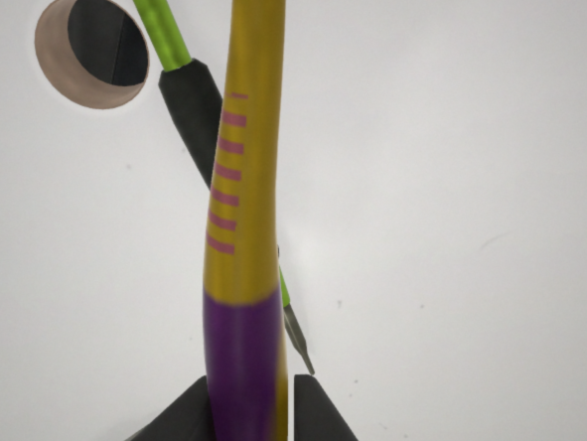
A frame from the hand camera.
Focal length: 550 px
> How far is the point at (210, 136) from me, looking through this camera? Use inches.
4.3
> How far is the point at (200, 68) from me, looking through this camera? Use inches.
4.1
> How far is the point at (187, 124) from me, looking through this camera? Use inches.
4.2
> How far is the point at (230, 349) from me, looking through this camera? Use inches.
2.6
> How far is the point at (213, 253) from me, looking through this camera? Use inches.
2.4
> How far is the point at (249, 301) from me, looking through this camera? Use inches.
2.5
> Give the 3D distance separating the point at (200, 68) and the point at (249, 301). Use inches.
2.3
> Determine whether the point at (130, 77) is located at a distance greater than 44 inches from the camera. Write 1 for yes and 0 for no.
0
